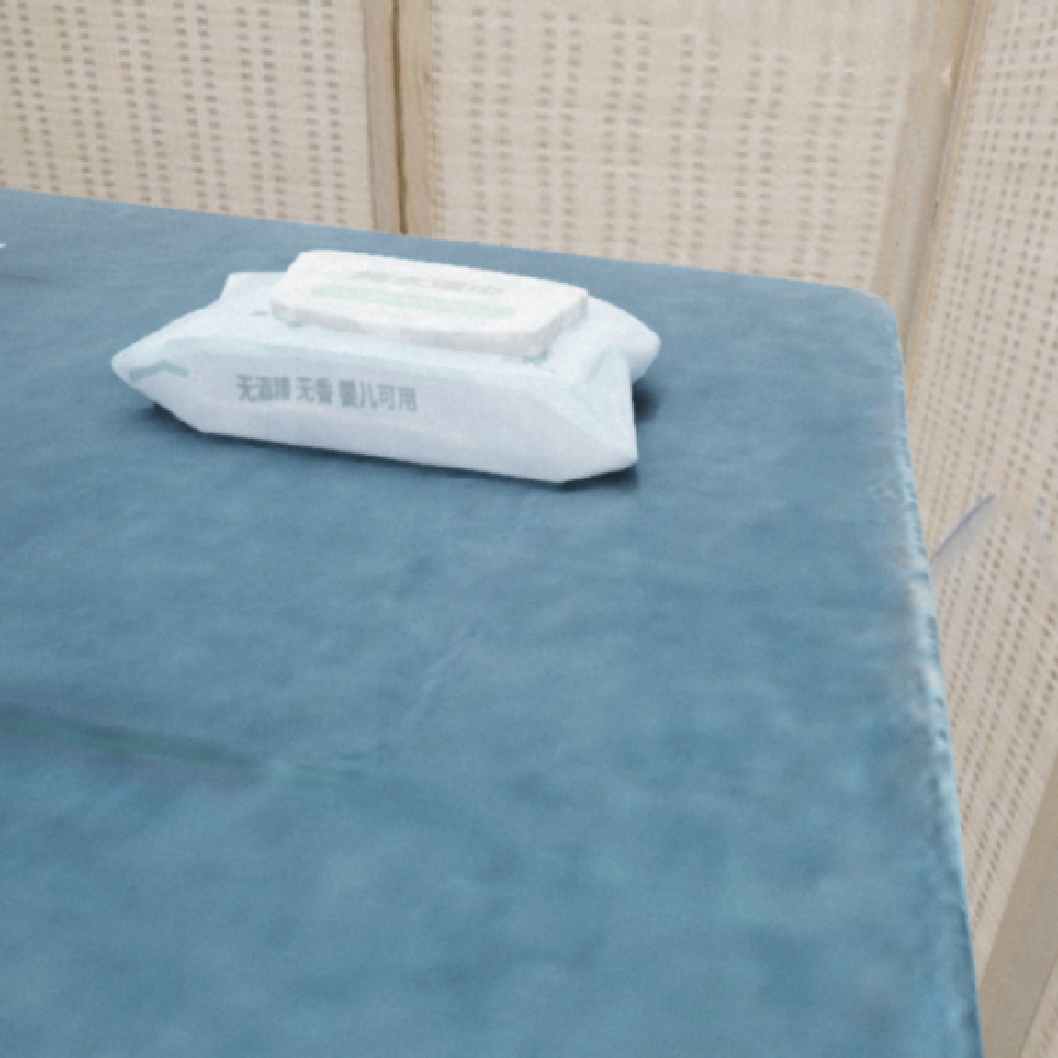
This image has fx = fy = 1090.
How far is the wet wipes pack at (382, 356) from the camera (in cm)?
41.8
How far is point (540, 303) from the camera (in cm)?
42.4
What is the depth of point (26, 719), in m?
0.266
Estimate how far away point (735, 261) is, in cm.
104.1
